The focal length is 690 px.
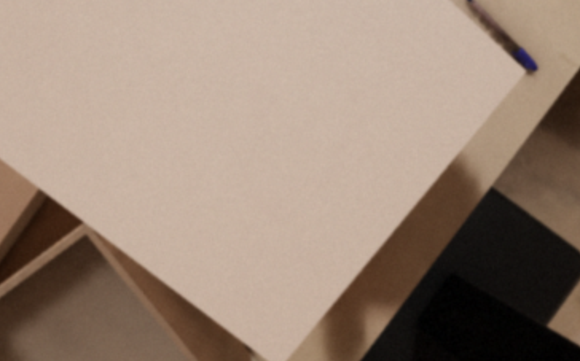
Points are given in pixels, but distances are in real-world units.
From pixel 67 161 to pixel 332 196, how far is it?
15.3 cm

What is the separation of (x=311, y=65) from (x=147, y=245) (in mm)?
141

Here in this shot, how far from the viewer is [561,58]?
89.6cm

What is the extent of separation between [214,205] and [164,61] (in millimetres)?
87

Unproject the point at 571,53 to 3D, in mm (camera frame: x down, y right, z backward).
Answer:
(-162, 359, -897)

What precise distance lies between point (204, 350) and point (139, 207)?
22.7 cm

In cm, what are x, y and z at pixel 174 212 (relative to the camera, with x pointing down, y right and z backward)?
(1.9, -6.7, -39.8)

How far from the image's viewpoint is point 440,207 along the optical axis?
892 mm

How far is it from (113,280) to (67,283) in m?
0.040

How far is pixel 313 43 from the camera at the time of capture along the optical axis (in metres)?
0.400

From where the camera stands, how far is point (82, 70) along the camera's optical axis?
38.5 centimetres

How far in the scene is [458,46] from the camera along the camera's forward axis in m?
0.410

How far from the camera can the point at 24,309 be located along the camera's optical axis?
591 mm

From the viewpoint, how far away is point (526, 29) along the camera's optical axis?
88.7 centimetres

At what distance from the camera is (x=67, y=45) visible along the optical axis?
383mm

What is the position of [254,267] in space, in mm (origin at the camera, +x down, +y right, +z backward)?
(52, -21, -407)

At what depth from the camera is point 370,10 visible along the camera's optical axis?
402 millimetres

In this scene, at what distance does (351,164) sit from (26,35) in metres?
0.196
